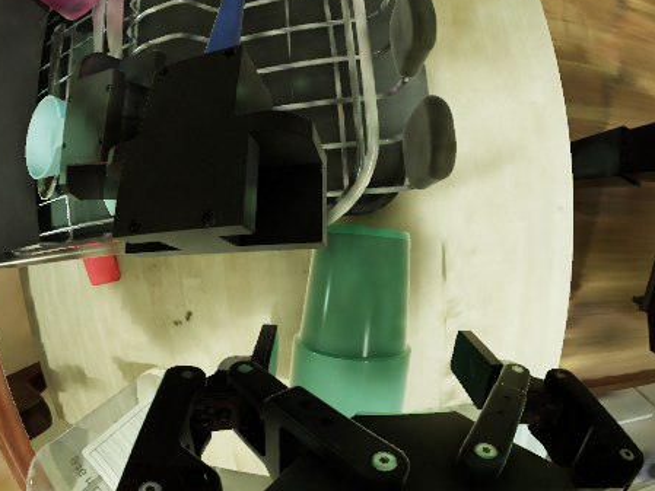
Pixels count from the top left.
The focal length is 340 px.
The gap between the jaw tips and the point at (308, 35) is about 228 millimetres.
